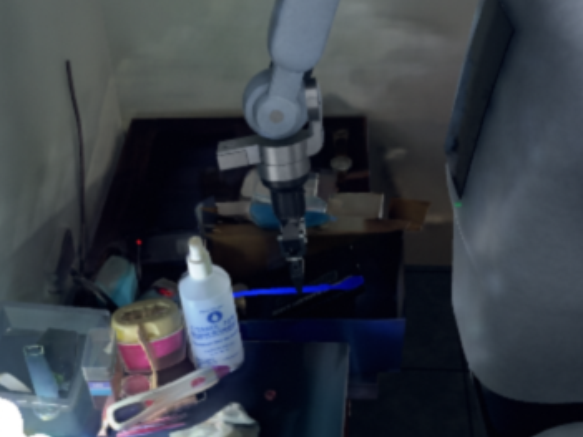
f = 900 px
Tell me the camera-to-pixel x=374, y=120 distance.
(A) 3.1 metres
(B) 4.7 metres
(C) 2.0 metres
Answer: C
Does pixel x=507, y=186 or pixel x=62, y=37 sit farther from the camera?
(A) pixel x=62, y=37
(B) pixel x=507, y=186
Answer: A
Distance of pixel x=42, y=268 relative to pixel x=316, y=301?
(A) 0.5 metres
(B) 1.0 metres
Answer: A
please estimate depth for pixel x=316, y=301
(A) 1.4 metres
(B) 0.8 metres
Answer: A
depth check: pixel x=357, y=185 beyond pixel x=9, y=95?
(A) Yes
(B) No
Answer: A
